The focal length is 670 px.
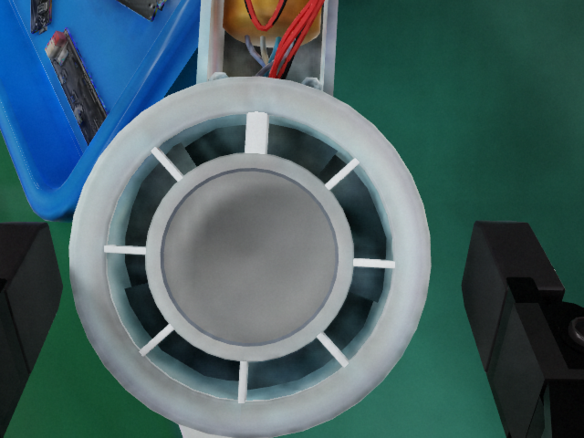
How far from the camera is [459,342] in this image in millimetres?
230

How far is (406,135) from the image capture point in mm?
250

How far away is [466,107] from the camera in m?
0.234

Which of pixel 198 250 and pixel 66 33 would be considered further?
pixel 66 33

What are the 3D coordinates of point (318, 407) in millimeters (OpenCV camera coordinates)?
(4, 30, 105)

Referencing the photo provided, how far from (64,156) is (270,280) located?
0.931ft

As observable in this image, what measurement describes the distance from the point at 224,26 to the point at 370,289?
0.203 feet

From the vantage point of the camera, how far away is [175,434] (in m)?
0.331

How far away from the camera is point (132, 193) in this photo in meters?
0.116

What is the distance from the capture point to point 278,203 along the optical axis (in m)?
0.106

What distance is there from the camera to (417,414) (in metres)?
0.239

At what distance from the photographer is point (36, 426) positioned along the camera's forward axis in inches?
16.41

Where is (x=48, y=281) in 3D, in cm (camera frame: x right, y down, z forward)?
(-4.1, 1.0, 11.2)

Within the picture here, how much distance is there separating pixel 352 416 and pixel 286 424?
0.159 meters

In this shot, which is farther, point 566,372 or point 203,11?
point 203,11

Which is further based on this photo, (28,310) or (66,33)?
(66,33)

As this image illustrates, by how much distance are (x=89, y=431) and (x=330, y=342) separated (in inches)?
12.38
